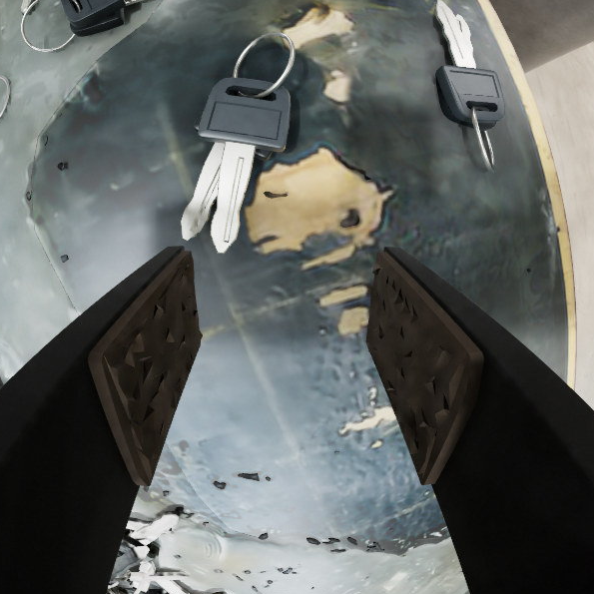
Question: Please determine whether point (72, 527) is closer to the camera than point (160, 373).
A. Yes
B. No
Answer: A

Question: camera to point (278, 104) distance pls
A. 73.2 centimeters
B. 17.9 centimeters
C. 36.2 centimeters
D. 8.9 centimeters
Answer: D

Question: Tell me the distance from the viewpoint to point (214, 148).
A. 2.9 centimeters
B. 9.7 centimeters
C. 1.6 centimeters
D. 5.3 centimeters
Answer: B

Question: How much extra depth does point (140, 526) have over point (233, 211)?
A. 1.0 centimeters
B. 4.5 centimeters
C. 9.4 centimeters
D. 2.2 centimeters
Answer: D

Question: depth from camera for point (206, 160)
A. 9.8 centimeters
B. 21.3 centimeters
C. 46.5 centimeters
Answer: A

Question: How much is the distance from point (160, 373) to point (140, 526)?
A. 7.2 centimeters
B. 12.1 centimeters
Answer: B

